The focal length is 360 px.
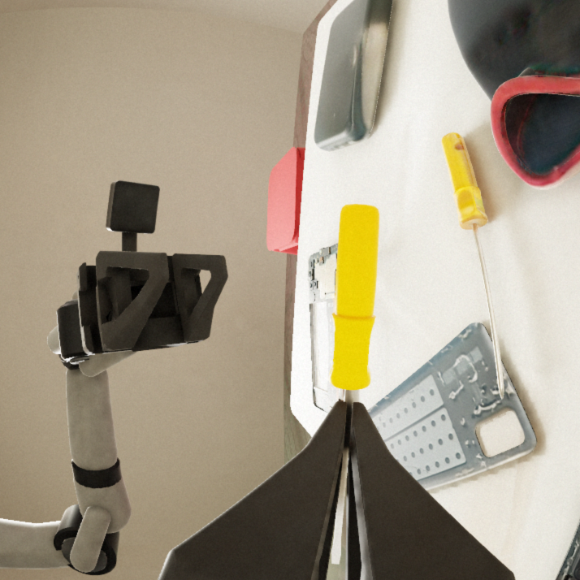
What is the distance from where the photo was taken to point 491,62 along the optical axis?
11.2 centimetres

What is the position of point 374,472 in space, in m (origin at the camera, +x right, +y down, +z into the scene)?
(0.015, 0.035, 0.061)

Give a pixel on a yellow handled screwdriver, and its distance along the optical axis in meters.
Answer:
(470,212), 0.150 meters

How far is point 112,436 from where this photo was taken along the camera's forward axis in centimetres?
36.4

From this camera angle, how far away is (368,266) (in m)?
0.092

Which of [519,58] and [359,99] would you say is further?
[359,99]

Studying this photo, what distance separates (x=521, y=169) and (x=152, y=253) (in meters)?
0.186

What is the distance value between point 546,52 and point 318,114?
253mm

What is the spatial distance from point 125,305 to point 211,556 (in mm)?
208

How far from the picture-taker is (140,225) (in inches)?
11.09

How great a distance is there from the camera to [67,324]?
288 millimetres

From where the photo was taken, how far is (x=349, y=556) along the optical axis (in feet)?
0.239

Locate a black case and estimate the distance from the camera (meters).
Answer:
(341, 73), 0.262 meters

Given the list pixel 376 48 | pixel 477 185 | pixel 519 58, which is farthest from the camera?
pixel 376 48

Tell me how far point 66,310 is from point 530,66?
37.1 centimetres

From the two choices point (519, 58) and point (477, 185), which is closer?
point (519, 58)

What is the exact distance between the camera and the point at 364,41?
0.746ft

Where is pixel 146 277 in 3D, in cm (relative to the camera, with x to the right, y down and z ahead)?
(-10.7, -0.9, 25.0)

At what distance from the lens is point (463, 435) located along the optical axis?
0.165 m
